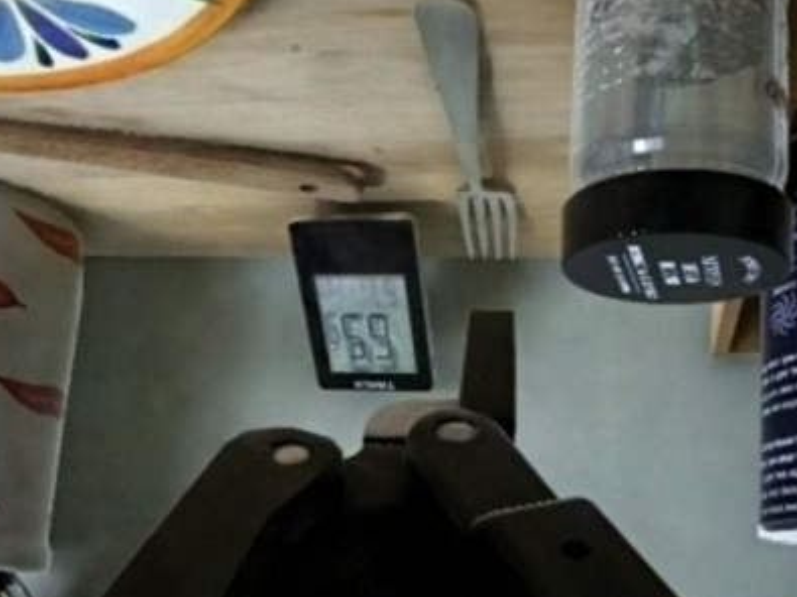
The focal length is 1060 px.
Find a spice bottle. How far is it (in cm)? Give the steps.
Position in the image: (672, 53)
Edges: (575, 56), (786, 56)
Span in pixels = 786 − 575 = 211 px
Real span ≈ 4.5 cm
Distance = focal length × real span / span in pixels = 1060 × 4.5 / 211 = 22.6 cm
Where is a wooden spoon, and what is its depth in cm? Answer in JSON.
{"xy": [194, 168], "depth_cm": 43.6}
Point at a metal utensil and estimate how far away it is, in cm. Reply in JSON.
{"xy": [448, 39], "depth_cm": 33.8}
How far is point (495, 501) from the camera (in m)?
0.109
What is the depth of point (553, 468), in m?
0.530
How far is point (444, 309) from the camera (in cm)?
55.7
